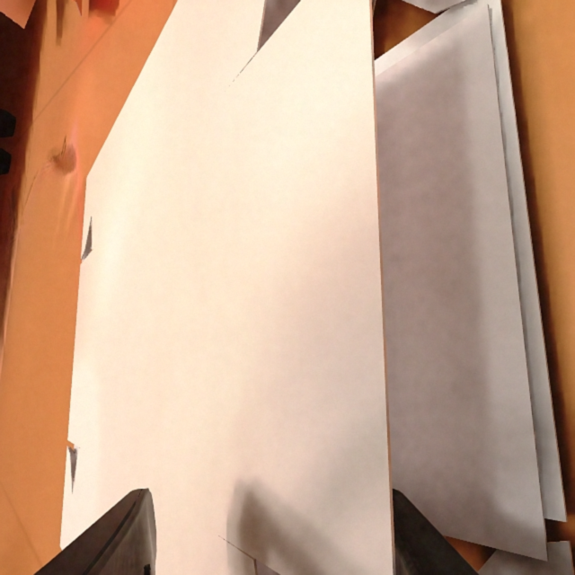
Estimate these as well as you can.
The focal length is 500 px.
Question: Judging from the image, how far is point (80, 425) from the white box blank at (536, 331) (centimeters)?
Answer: Point (80, 425) and the white box blank at (536, 331) are 25.0 cm apart.

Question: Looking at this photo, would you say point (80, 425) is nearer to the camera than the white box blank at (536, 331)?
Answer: no

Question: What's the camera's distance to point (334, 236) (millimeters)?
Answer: From the viewpoint of this photo, point (334, 236) is 85 mm away.

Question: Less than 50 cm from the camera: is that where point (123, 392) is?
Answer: yes

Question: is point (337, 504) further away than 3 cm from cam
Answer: yes

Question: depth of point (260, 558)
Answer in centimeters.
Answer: In camera coordinates, point (260, 558) has a depth of 9.6 cm.

